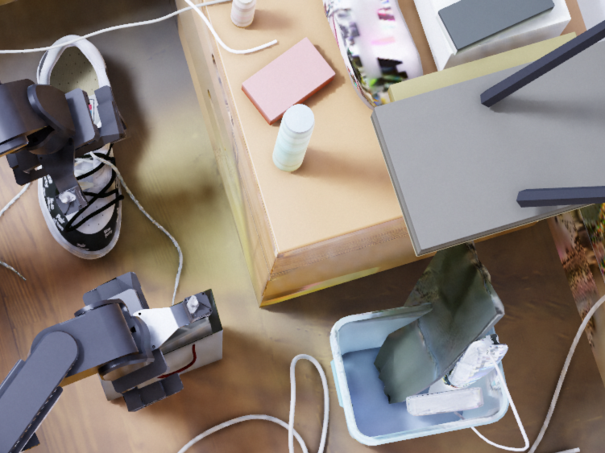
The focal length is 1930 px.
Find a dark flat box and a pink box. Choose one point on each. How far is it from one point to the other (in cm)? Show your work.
Dark flat box: at (573, 143), depth: about 190.3 cm
Pink box: at (294, 68), depth: about 199.9 cm
Difference across the image: about 28.5 cm
Depth difference = 199.9 - 190.3 = 9.6 cm
Total distance = sqrt(difference across the image^2 + depth difference^2) = sqrt(28.5^2 + 9.6^2) = 30.1 cm
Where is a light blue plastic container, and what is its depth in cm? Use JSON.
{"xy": [383, 417], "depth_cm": 241.8}
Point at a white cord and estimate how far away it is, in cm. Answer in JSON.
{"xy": [566, 363], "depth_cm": 240.9}
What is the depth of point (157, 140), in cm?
247.9
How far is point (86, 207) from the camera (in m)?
2.394
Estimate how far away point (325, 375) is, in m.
2.429
